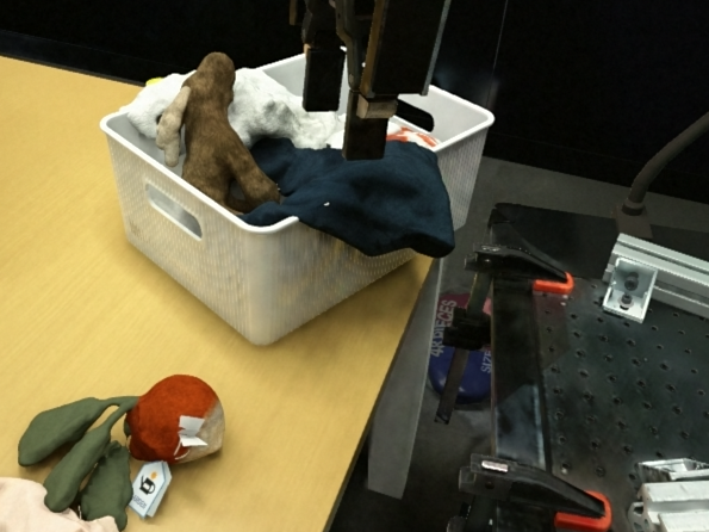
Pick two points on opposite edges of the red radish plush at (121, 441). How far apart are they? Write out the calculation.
True size ≈ 10.4 cm
Endpoints: (108, 398), (145, 515)
Apparent size = √((145 - 108)² + (515 - 398)²) = 123 px
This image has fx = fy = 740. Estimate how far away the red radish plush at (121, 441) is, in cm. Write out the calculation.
Distance from the camera = focal length · true size / apparent size = 740 · 10.4 / 123 = 62.6 cm
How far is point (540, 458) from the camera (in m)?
0.591
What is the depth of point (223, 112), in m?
0.833
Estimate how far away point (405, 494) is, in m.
1.514
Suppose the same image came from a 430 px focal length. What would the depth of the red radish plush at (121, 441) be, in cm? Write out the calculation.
Distance from the camera = focal length · true size / apparent size = 430 · 10.4 / 123 = 36.4 cm
